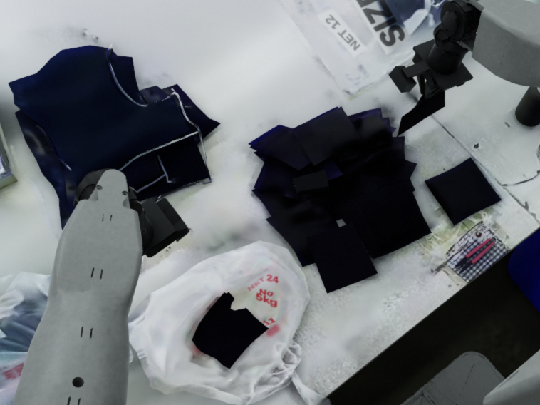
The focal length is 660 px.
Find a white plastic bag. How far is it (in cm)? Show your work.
Position in the image: (267, 372)
Edges: (139, 360), (298, 327)
Span in pixels = √((298 − 139)² + (360 − 327)²) = 162 px
Physical span ≈ 30.0 cm
Depth = focal length × physical span / span in pixels = 660 × 30.0 / 162 = 122.2 cm
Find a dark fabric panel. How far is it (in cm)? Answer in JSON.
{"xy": [93, 100], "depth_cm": 139.2}
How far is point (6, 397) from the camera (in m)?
1.149
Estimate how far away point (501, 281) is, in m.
2.074
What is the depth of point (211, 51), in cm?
151.5
